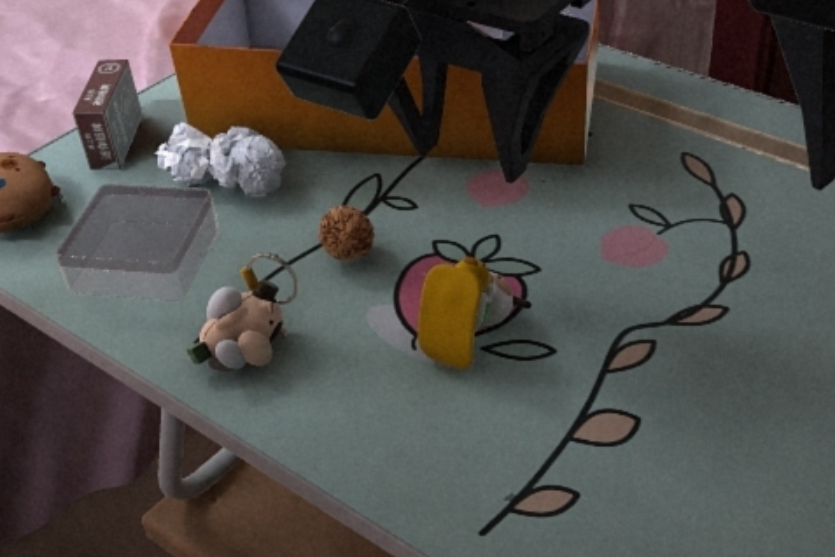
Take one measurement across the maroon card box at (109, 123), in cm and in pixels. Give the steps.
Real size ≈ 6.5 cm
Edges: (95, 66), (121, 166)
Size in pixels = sqrt((121 - 95)^2 + (166 - 66)^2) = 103 px
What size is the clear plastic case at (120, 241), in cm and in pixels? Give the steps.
Real size ≈ 7.4 cm
Edges: (64, 238), (210, 246)
Size in pixels = sqrt((210 - 64)^2 + (246 - 238)^2) = 146 px
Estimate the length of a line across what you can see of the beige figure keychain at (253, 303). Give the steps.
Real size ≈ 6.1 cm
Edges: (224, 371), (275, 254)
Size in pixels = sqrt((275 - 224)^2 + (371 - 254)^2) = 128 px
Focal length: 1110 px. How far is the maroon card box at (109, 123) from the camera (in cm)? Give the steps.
Distance from the camera = focal length * real size / size in pixels = 1110 * 6.5 / 103 = 70.0 cm
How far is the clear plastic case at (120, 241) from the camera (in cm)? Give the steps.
Distance from the camera = focal length * real size / size in pixels = 1110 * 7.4 / 146 = 56.3 cm
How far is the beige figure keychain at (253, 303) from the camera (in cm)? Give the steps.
Distance from the camera = focal length * real size / size in pixels = 1110 * 6.1 / 128 = 52.9 cm
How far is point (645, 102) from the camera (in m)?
0.711
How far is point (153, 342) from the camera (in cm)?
55.3
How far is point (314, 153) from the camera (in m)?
0.676
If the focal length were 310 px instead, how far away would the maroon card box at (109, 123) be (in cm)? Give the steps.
Distance from the camera = focal length * real size / size in pixels = 310 * 6.5 / 103 = 19.6 cm
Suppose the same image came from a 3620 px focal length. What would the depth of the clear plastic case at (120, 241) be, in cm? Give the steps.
Distance from the camera = focal length * real size / size in pixels = 3620 * 7.4 / 146 = 183.5 cm
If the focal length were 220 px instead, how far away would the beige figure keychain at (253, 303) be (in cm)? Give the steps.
Distance from the camera = focal length * real size / size in pixels = 220 * 6.1 / 128 = 10.5 cm
